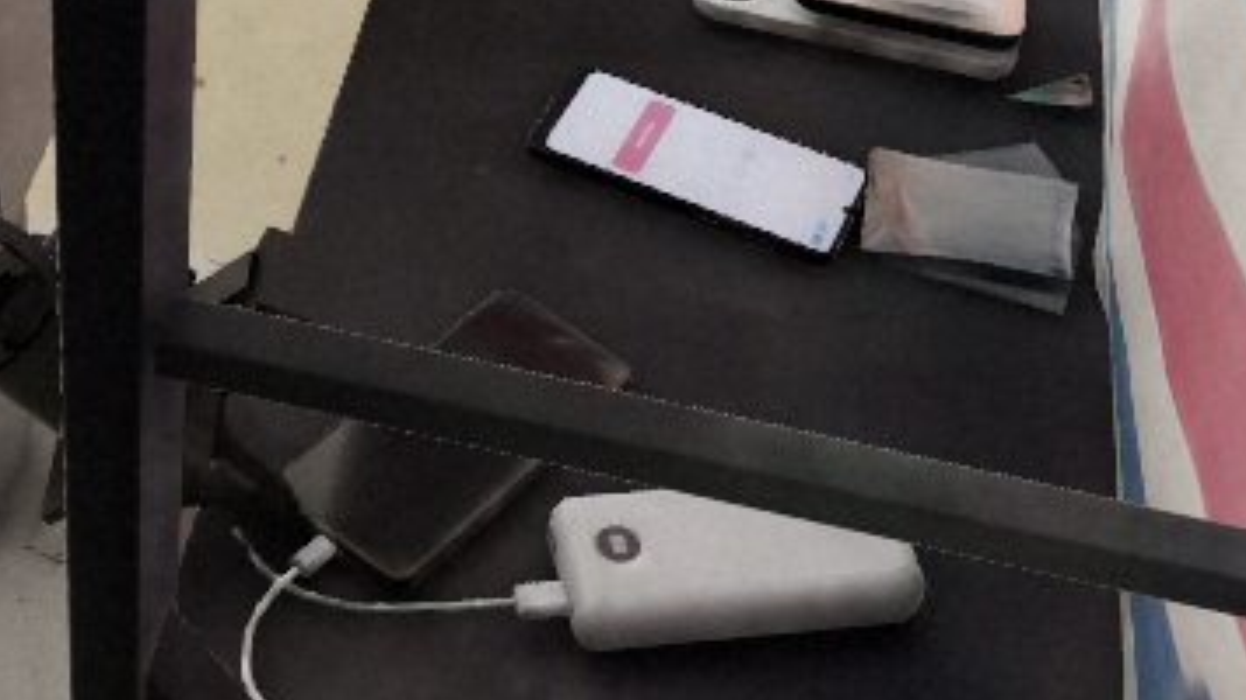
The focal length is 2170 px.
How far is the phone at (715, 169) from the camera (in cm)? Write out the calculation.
Actual size ≈ 16.5 cm
Edge pixels: (546, 106), (849, 220)
Apparent size = √((849 - 546)² + (220 - 106)²) = 324 px
Distance = focal length · actual size / apparent size = 2170 · 16.5 / 324 = 110.5 cm
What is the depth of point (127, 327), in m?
0.568
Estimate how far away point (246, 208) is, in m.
2.093
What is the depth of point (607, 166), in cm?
109.1
